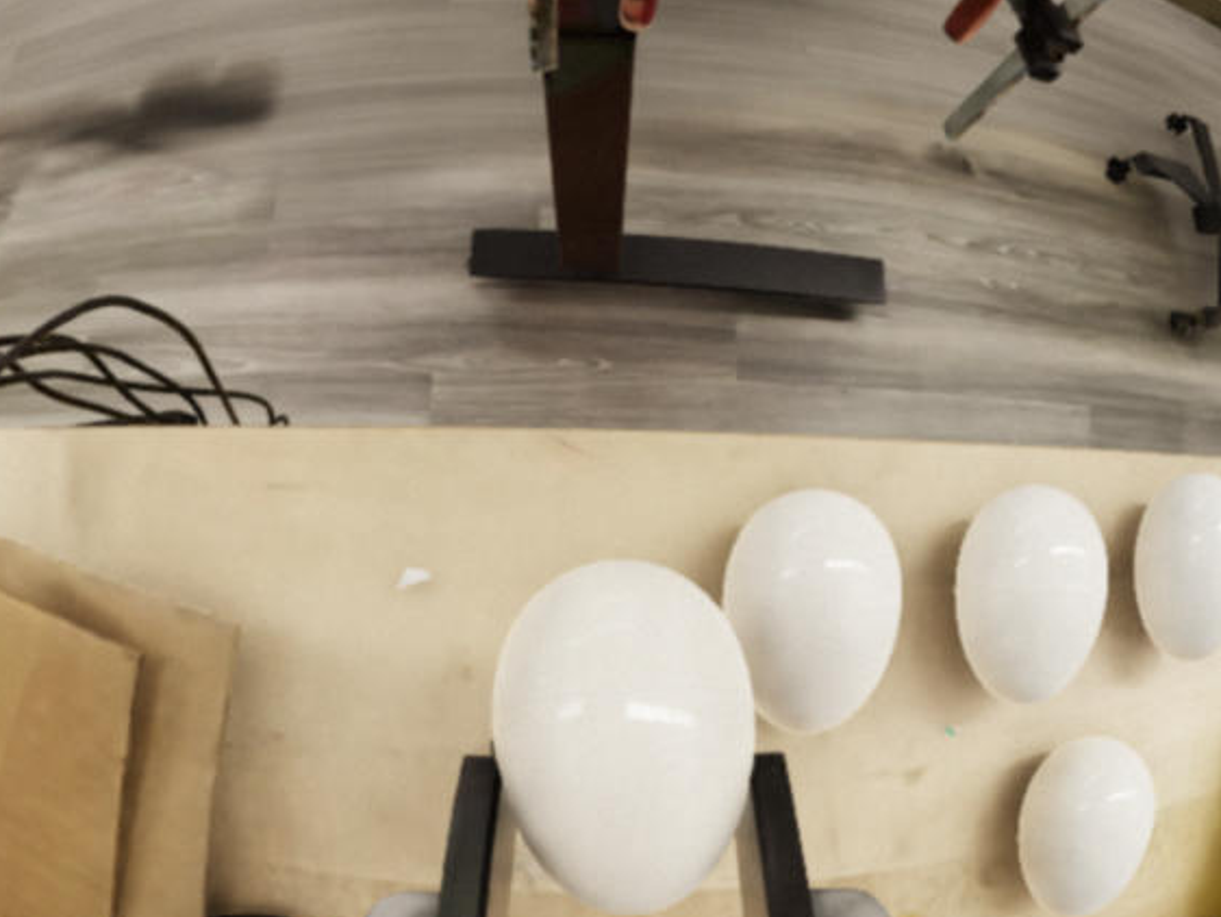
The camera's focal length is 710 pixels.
1. How wide is the white egg at 626,646, for grasping purposes?
42mm
2. What's the camera depth reading for the white egg at 626,646?
104mm
3. How far from the camera would you say the cardboard sheet at 22,813 is?
145mm
